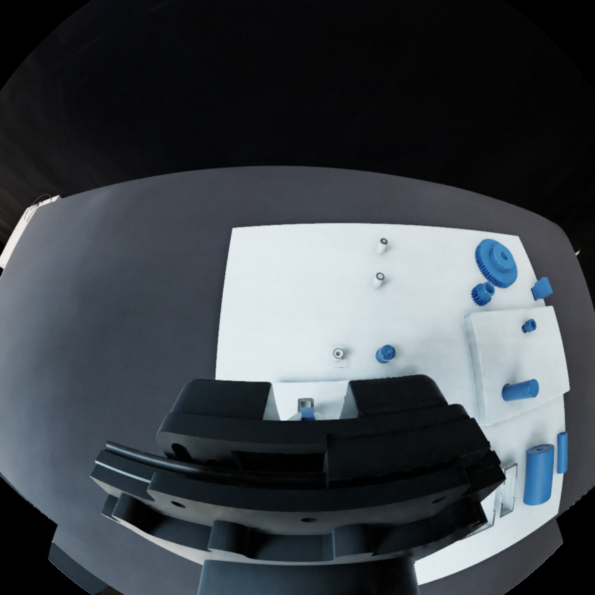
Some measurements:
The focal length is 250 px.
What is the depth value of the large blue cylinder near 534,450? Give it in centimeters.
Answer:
Estimated at 13.1 centimeters.
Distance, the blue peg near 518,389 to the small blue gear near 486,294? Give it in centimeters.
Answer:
9.7 centimeters
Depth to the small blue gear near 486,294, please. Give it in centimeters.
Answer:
It's 19.5 centimeters away.
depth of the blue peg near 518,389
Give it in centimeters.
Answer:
Depth: 14.0 centimeters.
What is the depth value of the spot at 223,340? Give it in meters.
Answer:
Approximately 0.209 meters.
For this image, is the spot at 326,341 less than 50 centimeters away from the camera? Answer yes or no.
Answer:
Yes.
